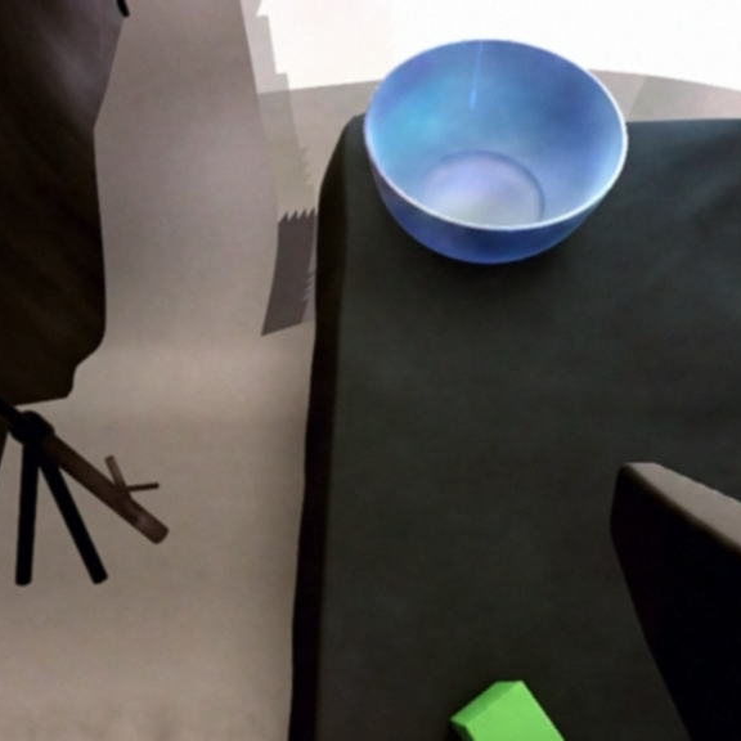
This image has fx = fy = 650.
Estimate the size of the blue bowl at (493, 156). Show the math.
Real size ≈ 15.2 cm
Opposite edges: (376, 186), (618, 105)
Size in the image = sqrt((618 - 376)^2 + (186 - 105)^2) = 255 px
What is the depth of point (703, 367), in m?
0.383
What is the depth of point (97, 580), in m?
1.040
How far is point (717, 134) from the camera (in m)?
0.464
